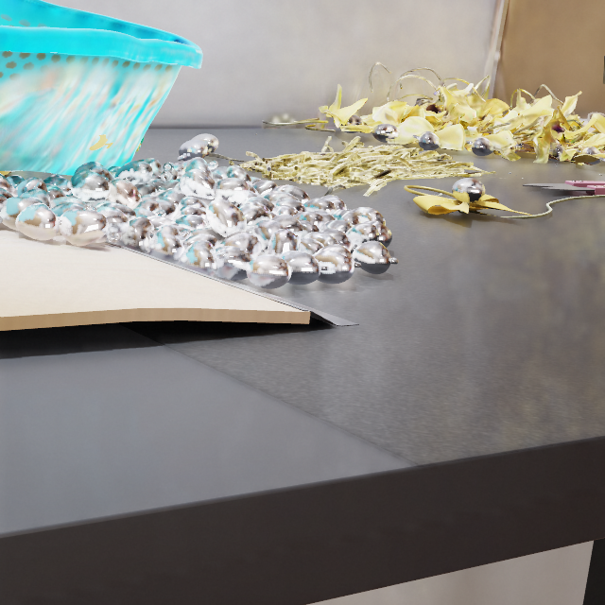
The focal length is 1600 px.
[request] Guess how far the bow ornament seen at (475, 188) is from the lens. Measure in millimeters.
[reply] Somewhere near 771 mm.
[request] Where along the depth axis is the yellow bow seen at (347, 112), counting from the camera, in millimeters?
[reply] Its depth is about 1038 mm.
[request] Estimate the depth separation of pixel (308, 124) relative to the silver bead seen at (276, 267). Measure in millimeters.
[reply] It's 506 mm farther away.
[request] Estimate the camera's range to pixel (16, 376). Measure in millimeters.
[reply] Depth: 430 mm.
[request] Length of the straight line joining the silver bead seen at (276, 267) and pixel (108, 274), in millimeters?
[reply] Close to 69 mm.
